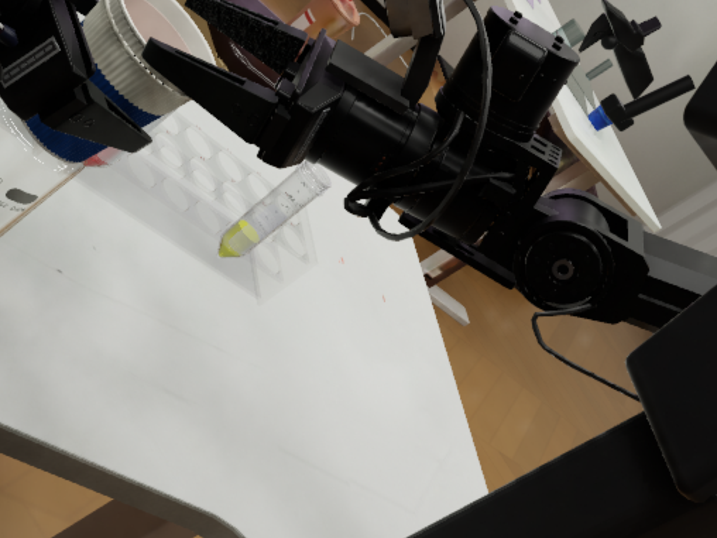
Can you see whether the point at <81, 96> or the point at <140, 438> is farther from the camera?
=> The point at <140, 438> is further away.
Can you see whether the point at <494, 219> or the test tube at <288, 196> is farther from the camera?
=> The test tube at <288, 196> is further away.
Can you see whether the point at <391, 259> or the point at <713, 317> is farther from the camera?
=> The point at <391, 259> is further away.
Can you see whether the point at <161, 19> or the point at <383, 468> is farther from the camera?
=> The point at <383, 468> is further away.
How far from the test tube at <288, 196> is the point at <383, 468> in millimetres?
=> 265 millimetres
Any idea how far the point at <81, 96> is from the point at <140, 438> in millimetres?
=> About 280 millimetres, straight-line.
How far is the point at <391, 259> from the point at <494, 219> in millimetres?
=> roughly 673 millimetres
